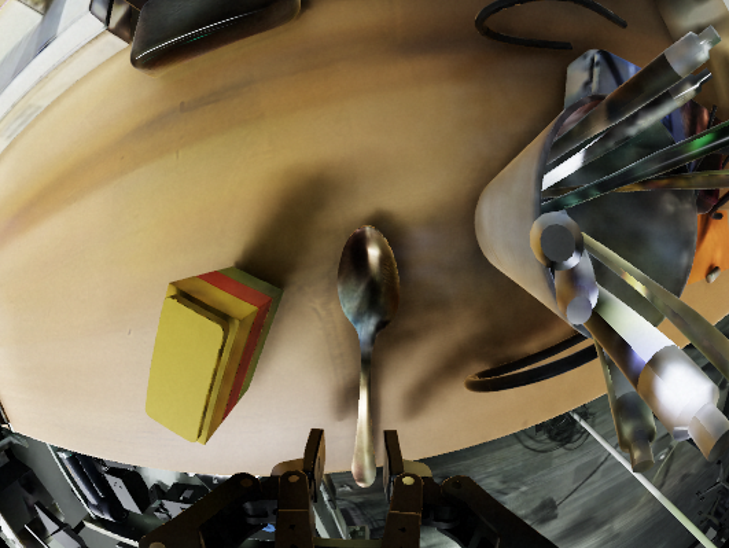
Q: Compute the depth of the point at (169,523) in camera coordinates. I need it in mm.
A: 72 mm
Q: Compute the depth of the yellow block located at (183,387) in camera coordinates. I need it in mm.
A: 102 mm
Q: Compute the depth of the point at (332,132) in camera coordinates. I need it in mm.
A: 149 mm
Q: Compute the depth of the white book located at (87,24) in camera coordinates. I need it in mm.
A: 96 mm
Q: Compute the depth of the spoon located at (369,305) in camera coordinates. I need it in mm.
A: 157 mm
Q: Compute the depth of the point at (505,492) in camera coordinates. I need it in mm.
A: 1239 mm
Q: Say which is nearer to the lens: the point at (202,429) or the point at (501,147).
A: The point at (202,429)
